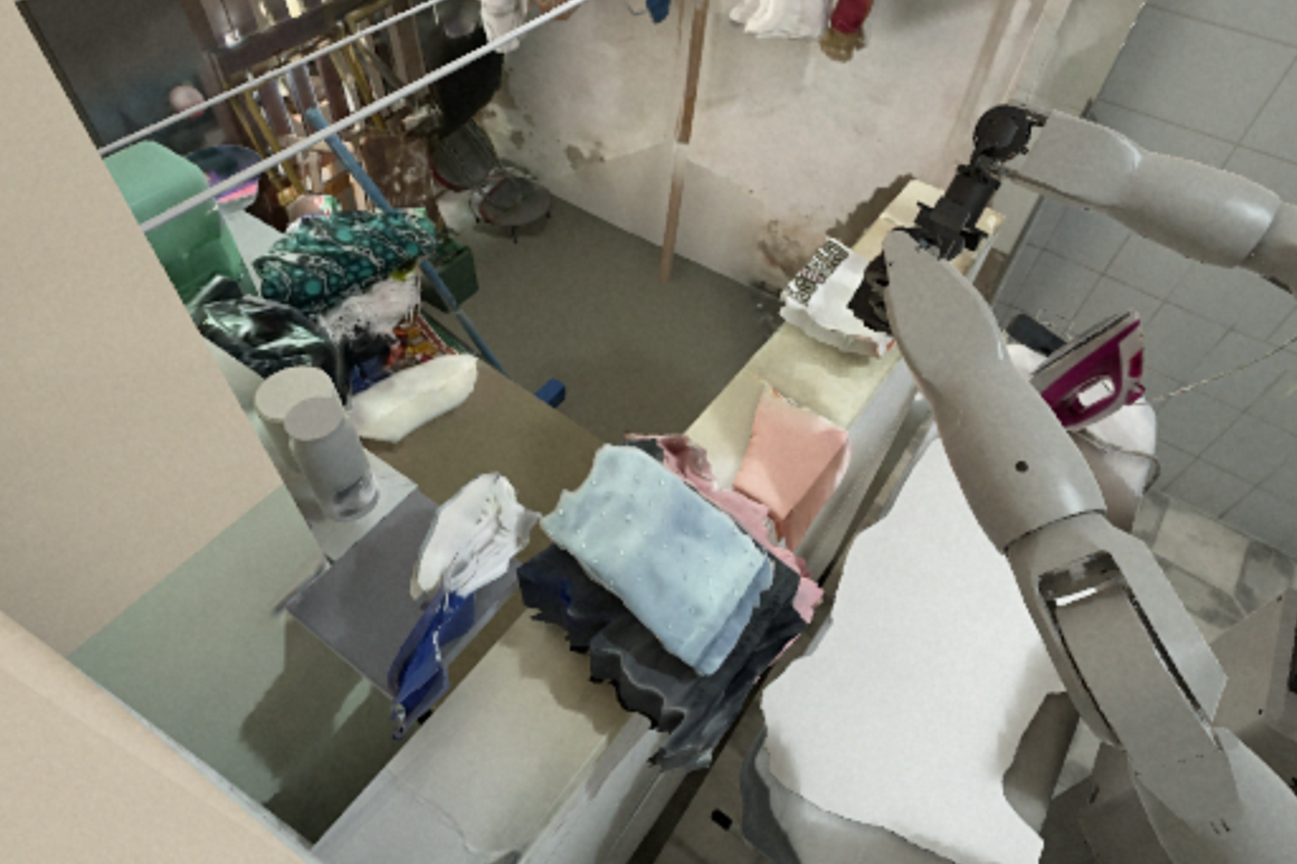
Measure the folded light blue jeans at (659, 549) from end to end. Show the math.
True size ≈ 19.0 cm
Opposite edges: (582, 484), (747, 625)
Apparent size = √((747 - 582)² + (625 - 484)²) = 217 px
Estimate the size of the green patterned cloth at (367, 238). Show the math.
True size ≈ 37.7 cm
Opposite edges: (261, 296), (425, 207)
Apparent size = √((425 - 261)² + (296 - 207)²) = 187 px
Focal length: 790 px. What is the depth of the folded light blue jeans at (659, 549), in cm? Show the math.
Distance from the camera = focal length × true size / apparent size = 790 × 19.0 / 217 = 69.2 cm
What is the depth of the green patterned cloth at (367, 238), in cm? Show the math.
Distance from the camera = focal length × true size / apparent size = 790 × 37.7 / 187 = 159.3 cm
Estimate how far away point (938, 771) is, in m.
1.041
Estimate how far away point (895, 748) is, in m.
1.057
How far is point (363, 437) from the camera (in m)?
1.441
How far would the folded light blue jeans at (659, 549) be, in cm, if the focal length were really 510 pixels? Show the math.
Distance from the camera = focal length × true size / apparent size = 510 × 19.0 / 217 = 44.7 cm
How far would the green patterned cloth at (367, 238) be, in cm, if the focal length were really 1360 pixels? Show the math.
Distance from the camera = focal length × true size / apparent size = 1360 × 37.7 / 187 = 274.2 cm
